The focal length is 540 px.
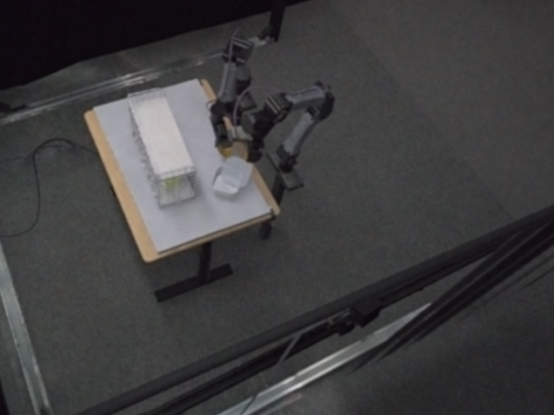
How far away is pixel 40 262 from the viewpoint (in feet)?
8.525

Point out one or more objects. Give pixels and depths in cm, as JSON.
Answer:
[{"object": "white wire rack", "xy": [151, 115], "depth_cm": 212.3}]

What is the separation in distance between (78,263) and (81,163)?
613 millimetres

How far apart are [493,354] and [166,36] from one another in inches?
97.64

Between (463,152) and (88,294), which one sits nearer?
(88,294)

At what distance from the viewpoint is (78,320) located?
2.487 m

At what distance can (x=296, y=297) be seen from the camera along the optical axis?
2.738 meters

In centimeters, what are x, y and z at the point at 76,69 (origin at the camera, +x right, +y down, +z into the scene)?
(-124.3, -86.4, 325.8)

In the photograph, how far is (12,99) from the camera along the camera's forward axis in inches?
120.80

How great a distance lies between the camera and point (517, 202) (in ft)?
10.720

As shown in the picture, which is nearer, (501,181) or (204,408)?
(204,408)

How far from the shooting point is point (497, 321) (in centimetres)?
285.6

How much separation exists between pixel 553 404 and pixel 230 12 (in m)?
2.712

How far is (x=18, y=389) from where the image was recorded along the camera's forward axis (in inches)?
90.08

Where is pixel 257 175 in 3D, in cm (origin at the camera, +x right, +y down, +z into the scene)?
(-8.5, -13.6, 232.7)

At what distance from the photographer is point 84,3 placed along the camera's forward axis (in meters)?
2.726

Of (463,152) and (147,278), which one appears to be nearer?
(147,278)

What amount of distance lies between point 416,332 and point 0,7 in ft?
7.745
